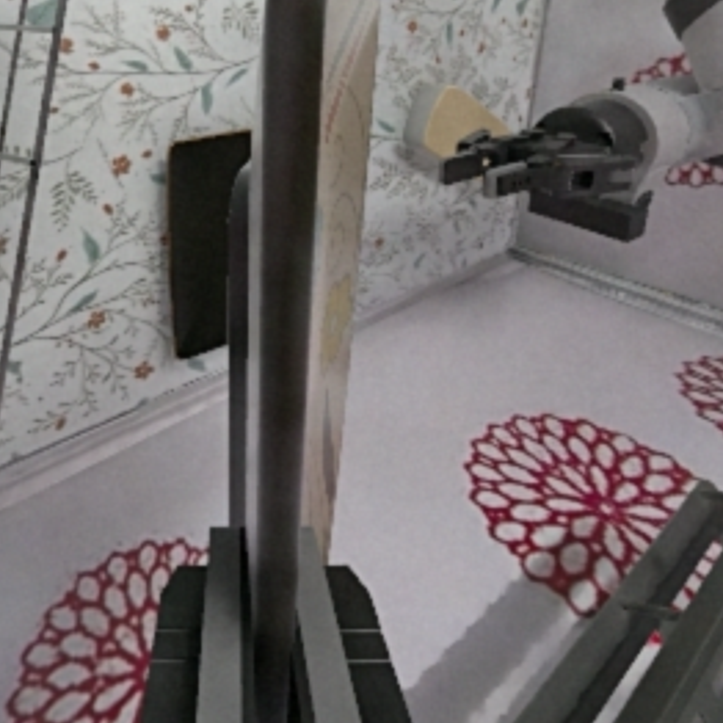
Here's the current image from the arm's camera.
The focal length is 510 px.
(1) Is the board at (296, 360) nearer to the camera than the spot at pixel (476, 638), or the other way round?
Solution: The board at (296, 360) is closest.
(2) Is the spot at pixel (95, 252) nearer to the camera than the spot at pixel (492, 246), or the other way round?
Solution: The spot at pixel (95, 252) is closest.
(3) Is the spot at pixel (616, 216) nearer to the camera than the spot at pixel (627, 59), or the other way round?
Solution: The spot at pixel (616, 216) is closest.
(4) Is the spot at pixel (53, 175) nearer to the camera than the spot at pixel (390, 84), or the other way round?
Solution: The spot at pixel (53, 175) is closest.
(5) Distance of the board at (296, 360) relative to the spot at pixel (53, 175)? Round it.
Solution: ~0.36 m
